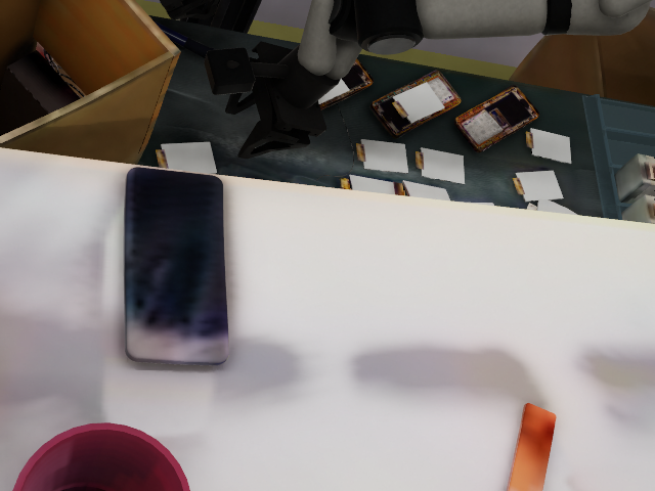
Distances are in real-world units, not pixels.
point-to-point distance the spot at (483, 435)–the spot at (273, 73)	49 centimetres
point-to-point distance the orange rectangular block at (522, 478)–the orange phone case at (451, 99)	72 centimetres
point-to-point distance the white rectangular panel at (548, 181)–the dark phone at (179, 256)	76 centimetres
point-to-point distance the spot at (194, 234)–the spot at (298, 7)	170 centimetres
point-to-point distance the spot at (43, 241)–the spot at (376, 15)	44 centimetres
the orange rectangular block at (522, 478) distance to camera	73 centimetres
range to the dark phone at (179, 256)	71 centimetres
closest between the white rectangular panel at (548, 181) and the spot at (483, 435)	the spot at (483, 435)
